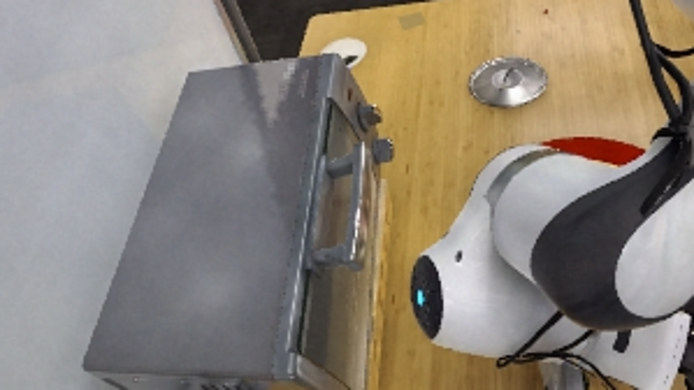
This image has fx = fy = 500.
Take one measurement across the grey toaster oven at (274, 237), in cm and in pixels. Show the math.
Physical span ≈ 26.5 cm
Opposite edges: (132, 223), (375, 248)
Apparent span = √((375 - 132)² + (248 - 223)²) = 244 px
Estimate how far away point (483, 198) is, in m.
0.391
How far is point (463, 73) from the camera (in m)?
0.865
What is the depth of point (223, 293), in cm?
43.7
